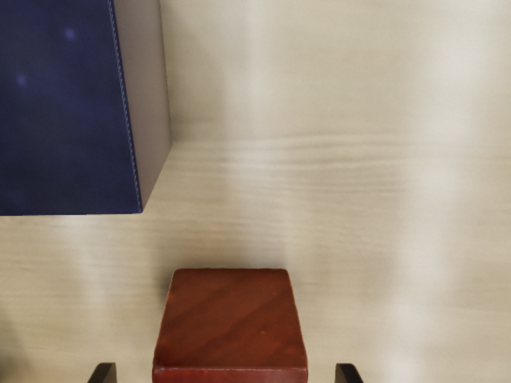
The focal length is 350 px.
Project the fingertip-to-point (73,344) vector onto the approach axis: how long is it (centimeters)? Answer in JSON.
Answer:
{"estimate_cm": 2.3}
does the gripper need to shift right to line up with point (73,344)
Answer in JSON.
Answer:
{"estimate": false}
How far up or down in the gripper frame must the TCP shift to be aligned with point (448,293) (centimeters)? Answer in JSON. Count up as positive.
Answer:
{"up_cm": 2.5}
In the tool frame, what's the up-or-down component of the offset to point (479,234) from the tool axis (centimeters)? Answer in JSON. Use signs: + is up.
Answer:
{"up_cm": 5.6}
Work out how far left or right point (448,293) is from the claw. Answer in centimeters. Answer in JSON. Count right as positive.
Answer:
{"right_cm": 10.1}
